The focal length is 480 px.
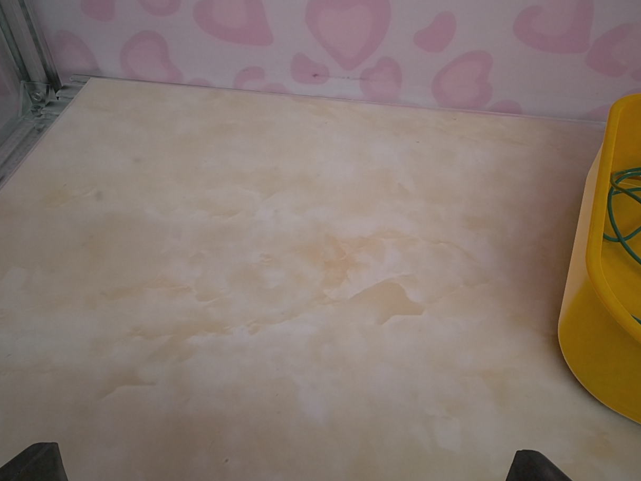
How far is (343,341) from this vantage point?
25.9 cm

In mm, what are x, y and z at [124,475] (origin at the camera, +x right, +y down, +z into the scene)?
(-85, 102, 205)

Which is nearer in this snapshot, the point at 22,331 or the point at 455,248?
the point at 22,331

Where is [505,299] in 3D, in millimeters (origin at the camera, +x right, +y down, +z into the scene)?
(111, 36, 287)

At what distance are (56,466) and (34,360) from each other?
173 mm

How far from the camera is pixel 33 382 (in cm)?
23.1

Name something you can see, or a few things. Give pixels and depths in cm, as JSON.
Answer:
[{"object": "dark green cable", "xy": [616, 239], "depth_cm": 31.5}]

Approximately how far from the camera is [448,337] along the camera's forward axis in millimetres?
266

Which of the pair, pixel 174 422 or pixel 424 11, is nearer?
pixel 174 422

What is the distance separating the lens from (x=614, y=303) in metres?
0.203

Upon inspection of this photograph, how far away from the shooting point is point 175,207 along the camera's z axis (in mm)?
323

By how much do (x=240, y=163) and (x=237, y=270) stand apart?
10.5 centimetres

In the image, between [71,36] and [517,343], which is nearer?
[517,343]

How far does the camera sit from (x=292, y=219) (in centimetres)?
32.2

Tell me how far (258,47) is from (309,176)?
164 millimetres

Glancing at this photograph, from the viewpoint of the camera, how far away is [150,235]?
0.303 meters

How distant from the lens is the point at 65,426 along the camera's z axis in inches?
8.57

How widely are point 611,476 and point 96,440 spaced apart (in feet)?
0.778
